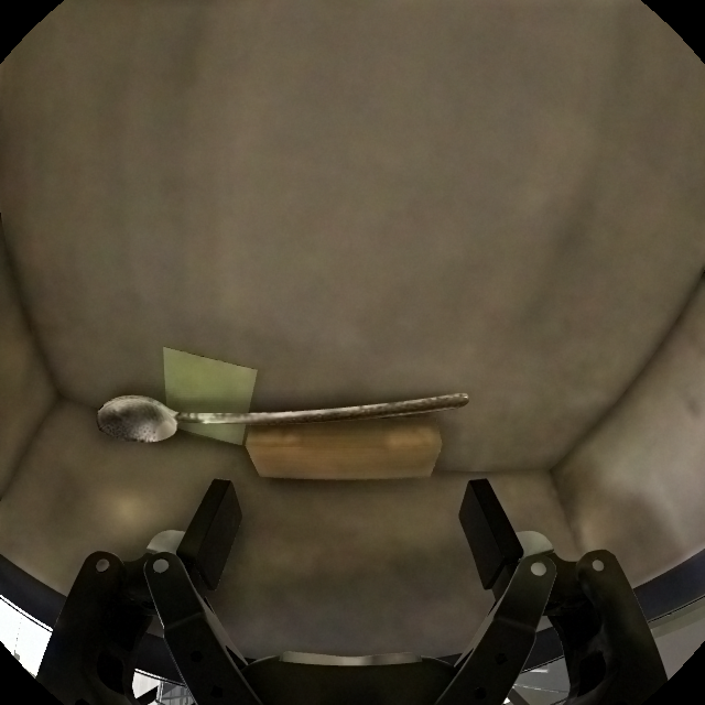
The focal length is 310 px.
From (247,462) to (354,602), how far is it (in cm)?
7.8

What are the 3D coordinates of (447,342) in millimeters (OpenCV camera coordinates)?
(31, -3, 100)

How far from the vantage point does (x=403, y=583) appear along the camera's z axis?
0.357 feet

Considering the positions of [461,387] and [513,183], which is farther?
[461,387]

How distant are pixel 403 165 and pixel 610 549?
192 millimetres

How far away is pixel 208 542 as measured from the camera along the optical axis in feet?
0.25

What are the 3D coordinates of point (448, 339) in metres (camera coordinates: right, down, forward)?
(0.032, -0.004, 0.099)

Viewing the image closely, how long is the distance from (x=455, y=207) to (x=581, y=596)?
11.3 centimetres

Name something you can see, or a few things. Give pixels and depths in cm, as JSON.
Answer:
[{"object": "teaspoon", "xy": [129, 424], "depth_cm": 12.0}]

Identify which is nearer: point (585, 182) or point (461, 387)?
point (585, 182)

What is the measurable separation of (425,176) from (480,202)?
0.054ft

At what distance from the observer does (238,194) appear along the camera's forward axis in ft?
0.23

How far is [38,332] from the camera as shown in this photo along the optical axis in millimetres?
94

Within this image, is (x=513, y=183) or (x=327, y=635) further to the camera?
(x=327, y=635)

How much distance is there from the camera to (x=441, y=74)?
0.167ft

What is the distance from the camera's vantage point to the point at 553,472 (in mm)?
159

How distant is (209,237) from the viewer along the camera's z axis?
0.252 ft

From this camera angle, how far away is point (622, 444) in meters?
0.11
